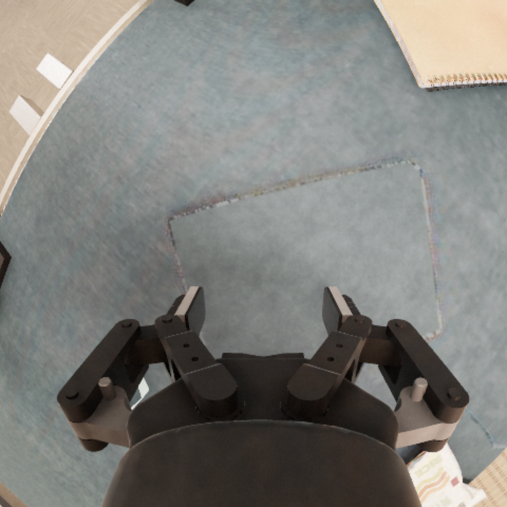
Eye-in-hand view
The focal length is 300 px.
<question>Question for the scene: gripper goes 9.2 inches ahead in its facing direction — is the tan notebook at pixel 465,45 still beyond it? (Y/N)</question>
<answer>N</answer>
<question>How far does the TCP still need to travel forward to reach the level of the spot at pixel 418,62?</question>
<answer>3.6 inches</answer>
<question>the move, not forward, that aims the claw at the spot at pixel 449,2?</question>
<answer>right 7.9 inches, up 11.0 inches</answer>
<question>Horizontal alignment with the tan notebook requires moving which way, left or right?</question>
<answer>right</answer>
<question>How far must the jaws travel forward to reach the level of the spot at pixel 419,79?</question>
<answer>3.6 inches</answer>
<question>What forward distance along the approach axis separates the fingertips from the spot at pixel 449,2?</question>
<answer>4.2 inches</answer>
<question>how to center the jaws on the spot at pixel 418,62? left or right, up or down, how much</question>
<answer>right 5.5 inches, up 7.2 inches</answer>
